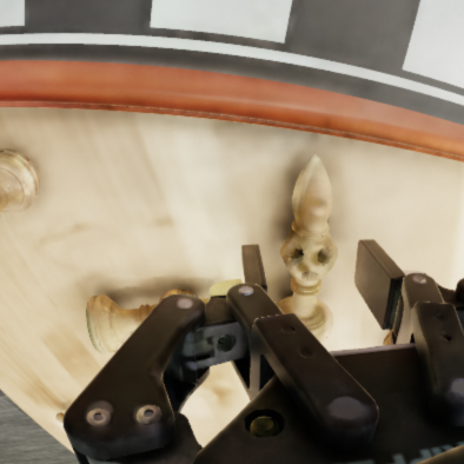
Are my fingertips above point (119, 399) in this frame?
Yes
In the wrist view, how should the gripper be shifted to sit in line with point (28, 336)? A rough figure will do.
Left 15 centimeters, down 6 centimeters
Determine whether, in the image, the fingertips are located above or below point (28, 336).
Above
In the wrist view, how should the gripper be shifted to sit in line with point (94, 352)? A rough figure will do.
Left 11 centimeters, down 8 centimeters
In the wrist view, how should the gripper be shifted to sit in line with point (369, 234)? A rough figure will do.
Right 3 centimeters, up 1 centimeter
